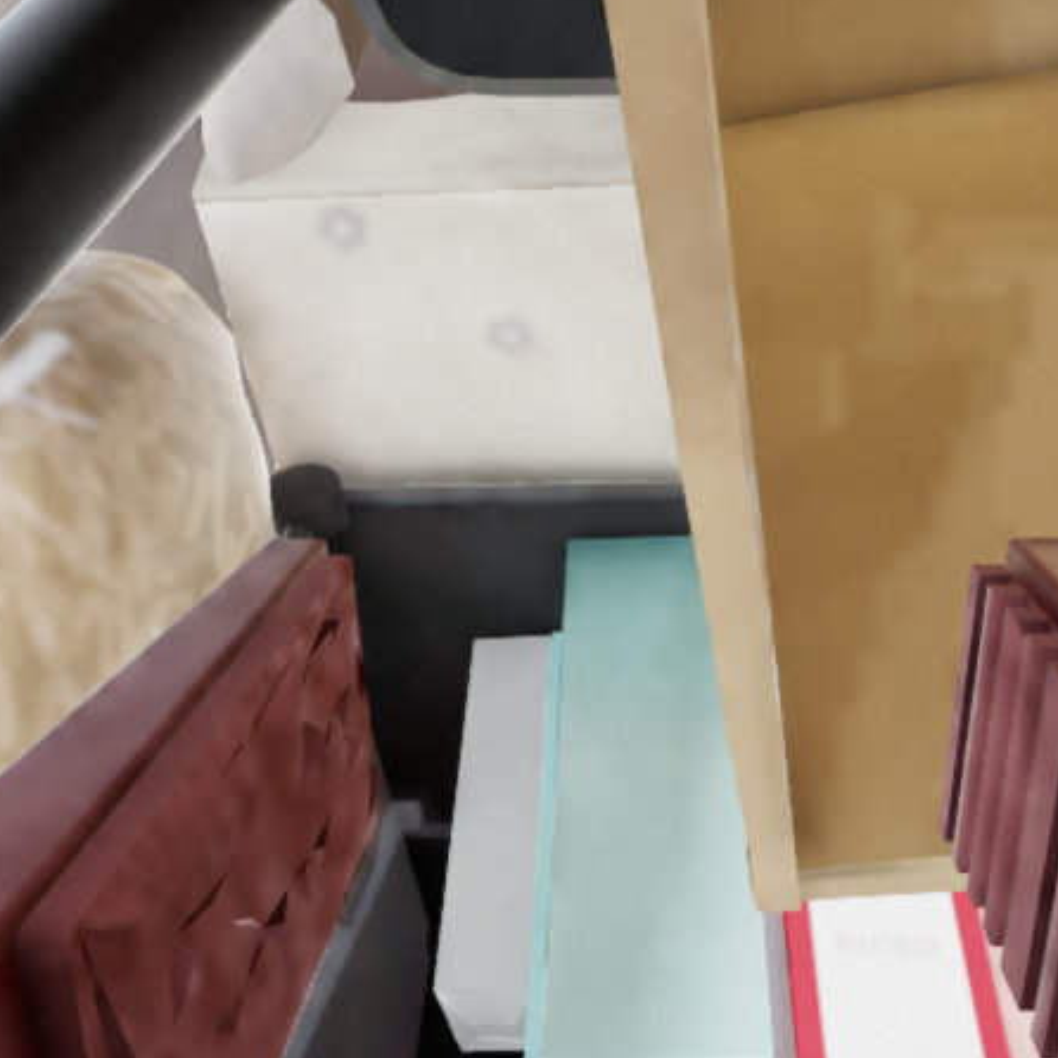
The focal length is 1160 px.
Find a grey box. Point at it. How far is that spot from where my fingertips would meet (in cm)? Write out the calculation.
Where the fingertips would meet: pixel (661, 691), depth ~ 8.3 cm
Grey box: pixel (501, 959), depth ~ 36.6 cm
Forward = object depth - fingertip depth = 36.6 - 8.3 = 28.3 cm
Right of the fingertips ~ -3.3 cm
Down from the fingertips ~ 8.7 cm
Distance = sqrt(forward**2 + right**2 + down**2) = sqrt(28.3**2 + (-3.3)**2 + 8.7**2) = 29.8 cm
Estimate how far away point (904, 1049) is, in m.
0.288
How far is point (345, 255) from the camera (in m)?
0.356
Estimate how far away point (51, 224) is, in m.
0.200
